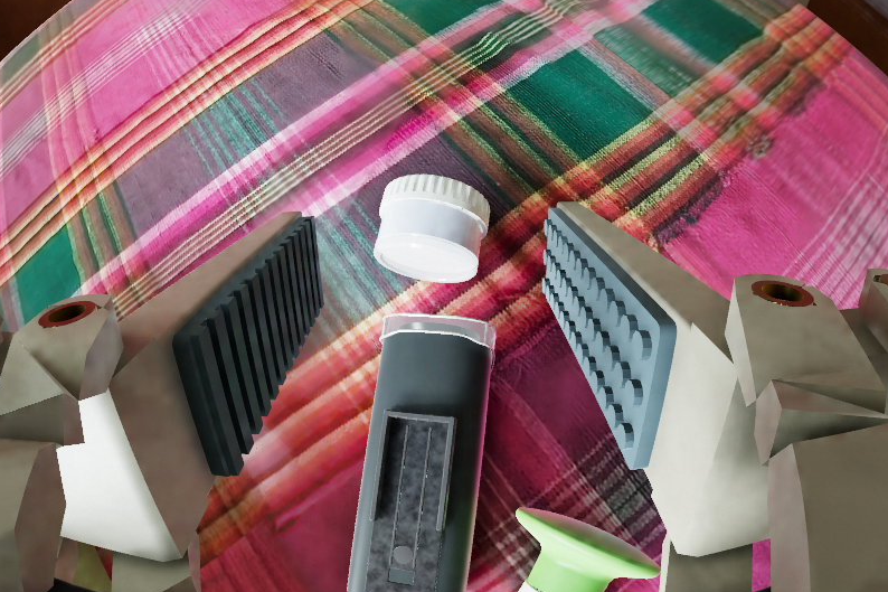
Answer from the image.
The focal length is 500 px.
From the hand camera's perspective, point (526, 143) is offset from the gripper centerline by 1.8 cm up.
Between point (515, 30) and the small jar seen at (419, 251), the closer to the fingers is the small jar seen at (419, 251).
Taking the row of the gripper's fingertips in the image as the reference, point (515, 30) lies above it.
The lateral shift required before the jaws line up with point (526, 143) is 2.9 cm to the right.
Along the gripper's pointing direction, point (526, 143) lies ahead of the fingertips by 6.1 cm.
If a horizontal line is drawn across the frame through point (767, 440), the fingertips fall above it.
